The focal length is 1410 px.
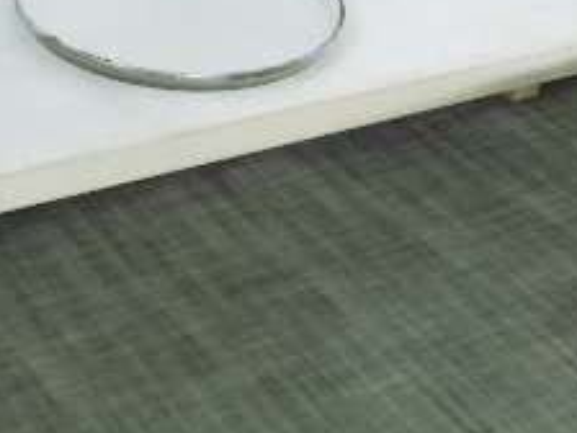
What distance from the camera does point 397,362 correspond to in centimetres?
139.8

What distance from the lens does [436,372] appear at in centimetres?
139.2

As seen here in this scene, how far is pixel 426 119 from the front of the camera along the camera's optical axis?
179.0cm

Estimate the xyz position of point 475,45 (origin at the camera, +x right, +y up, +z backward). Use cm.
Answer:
(13.3, 12.2, -100.7)

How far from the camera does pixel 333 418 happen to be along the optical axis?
4.330 ft

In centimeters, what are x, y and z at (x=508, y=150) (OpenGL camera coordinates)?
(27.3, 8.2, -175.3)

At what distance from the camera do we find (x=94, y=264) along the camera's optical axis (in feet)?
4.807

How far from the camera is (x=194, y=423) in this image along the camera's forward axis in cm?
129.1

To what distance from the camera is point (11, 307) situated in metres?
1.392

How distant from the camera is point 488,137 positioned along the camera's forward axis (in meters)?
1.772

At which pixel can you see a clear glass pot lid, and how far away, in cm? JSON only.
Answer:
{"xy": [153, 37], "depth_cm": 90.8}
